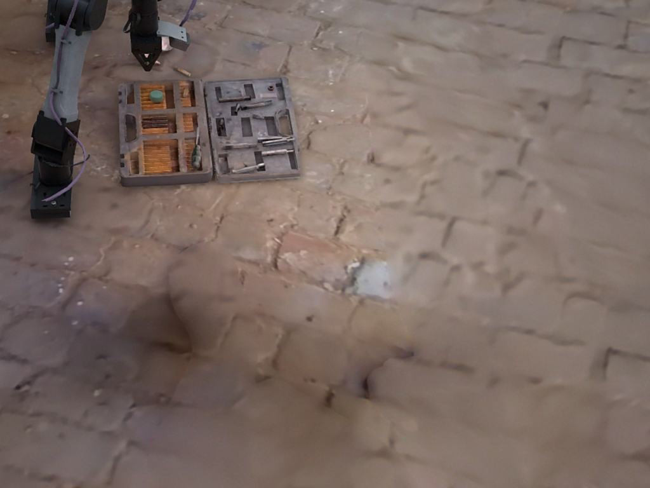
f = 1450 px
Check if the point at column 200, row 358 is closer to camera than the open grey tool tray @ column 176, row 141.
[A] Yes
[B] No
A
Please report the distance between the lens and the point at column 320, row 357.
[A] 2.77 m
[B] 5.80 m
A
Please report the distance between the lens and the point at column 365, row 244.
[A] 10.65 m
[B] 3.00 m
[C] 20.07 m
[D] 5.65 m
B
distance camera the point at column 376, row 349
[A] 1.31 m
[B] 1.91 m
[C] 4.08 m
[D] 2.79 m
D
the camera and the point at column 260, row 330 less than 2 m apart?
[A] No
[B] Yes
A
